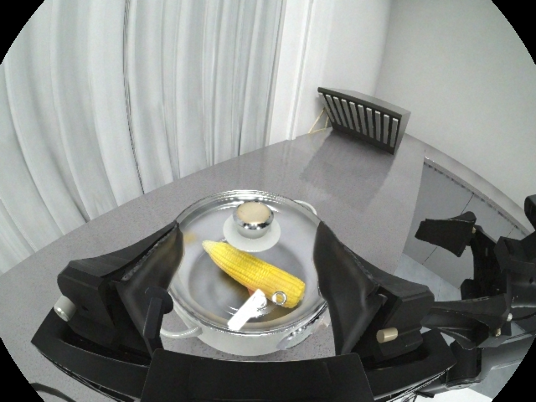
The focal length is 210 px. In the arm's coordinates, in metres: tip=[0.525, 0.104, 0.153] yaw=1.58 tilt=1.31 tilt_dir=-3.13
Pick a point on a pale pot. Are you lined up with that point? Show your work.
Pale pot: pixel (258, 344)
Where the gripper would land, going straight down: (246, 311)
Error right in the picture: about 0.015 m
Error up in the picture: about -0.024 m
Picture right, in the arm's axes = (cos(yaw), sin(yaw)) = (cos(1.58), sin(1.58)) = (-0.009, 1.000)
Picture up, in the arm's axes = (-sin(yaw), cos(yaw)) = (-1.000, -0.009)
Move = error right * picture right + error up * picture up = 0.015 * (-0.009, 1.000) + (-0.024) * (-1.000, -0.009) = (0.024, 0.015) m
New position = tip + move = (0.525, 0.104) + (0.024, 0.015) = (0.549, 0.119) m
Length of the move = sqrt(0.024^2 + 0.015^2) = 0.028 m
Lined up (within 0.02 m)? 0.028 >= 0.02, so no
